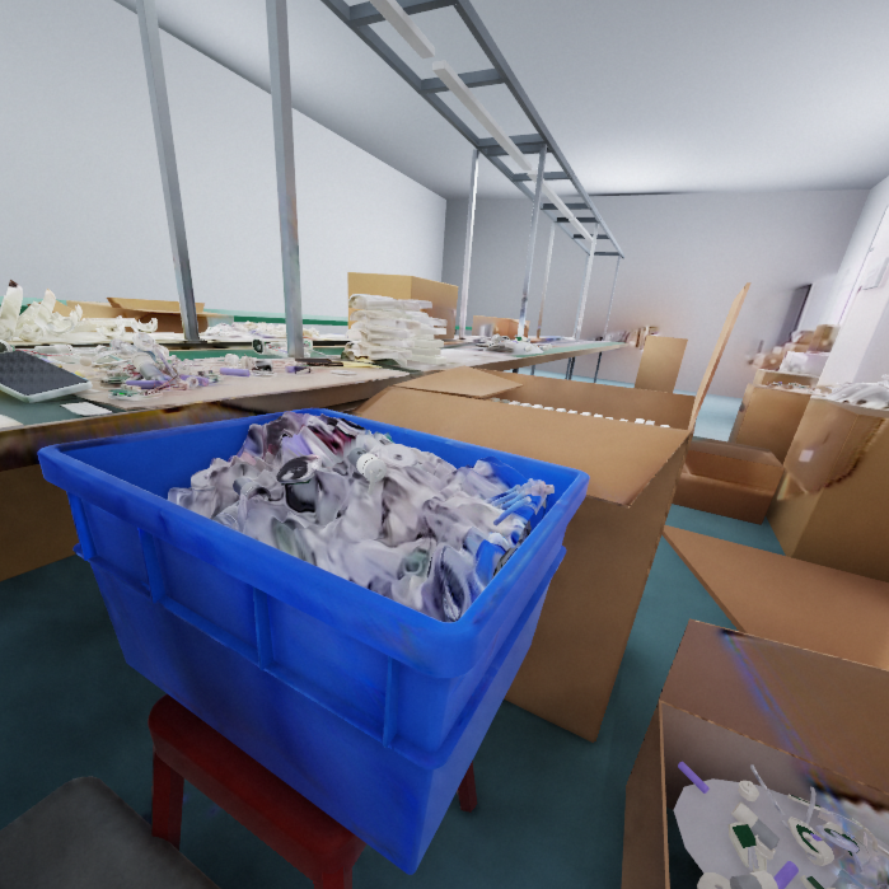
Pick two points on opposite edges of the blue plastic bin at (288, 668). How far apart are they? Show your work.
True span ~ 57.1 cm
Opposite edges: (49, 445), (512, 681)
Apparent span = sqrt((512 - 49)**2 + (681 - 445)**2) = 520 px
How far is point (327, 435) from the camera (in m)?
0.606
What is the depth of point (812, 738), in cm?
69.5
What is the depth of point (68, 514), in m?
1.420
